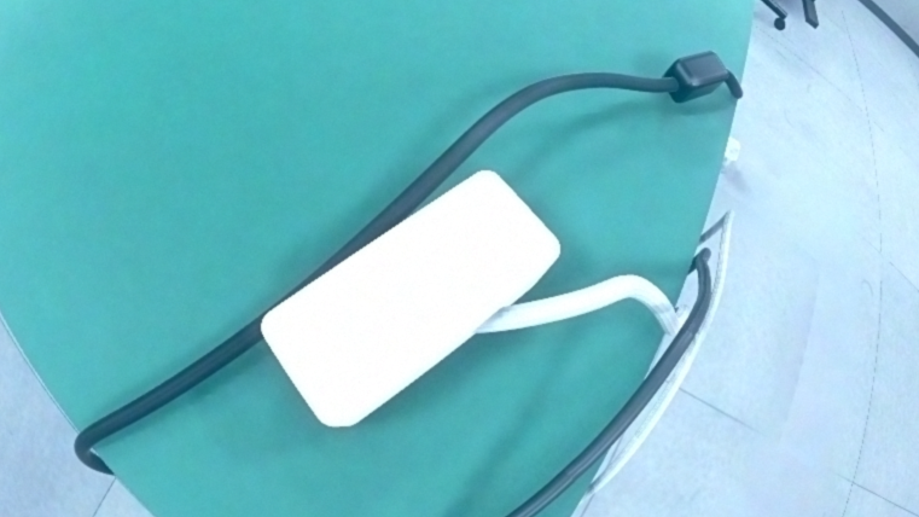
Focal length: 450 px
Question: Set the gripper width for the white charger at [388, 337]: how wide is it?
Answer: Around 25 millimeters across.

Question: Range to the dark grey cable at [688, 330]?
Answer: 77 millimeters from the camera.

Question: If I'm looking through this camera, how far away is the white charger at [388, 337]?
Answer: I'd say 73 millimeters.

